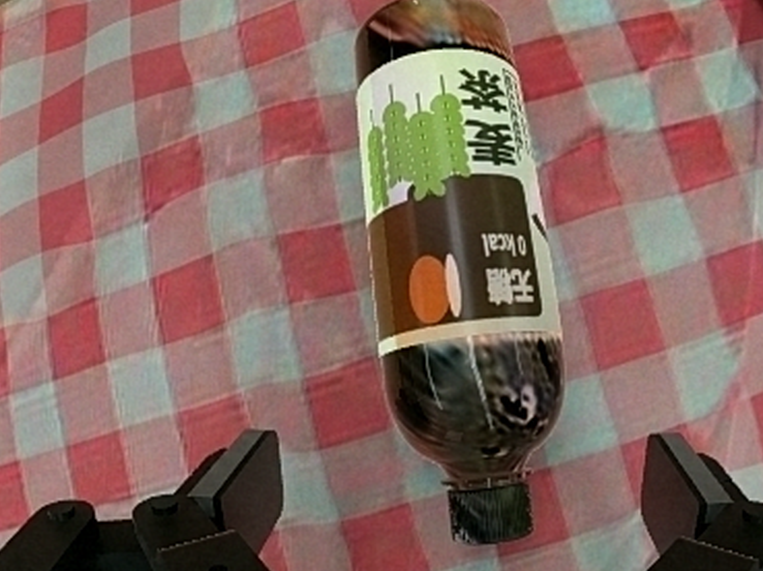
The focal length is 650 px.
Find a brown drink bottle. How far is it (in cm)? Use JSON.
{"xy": [468, 106], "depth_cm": 21.3}
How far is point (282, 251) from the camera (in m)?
0.277
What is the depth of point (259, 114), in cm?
28.9
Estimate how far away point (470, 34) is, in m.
0.221
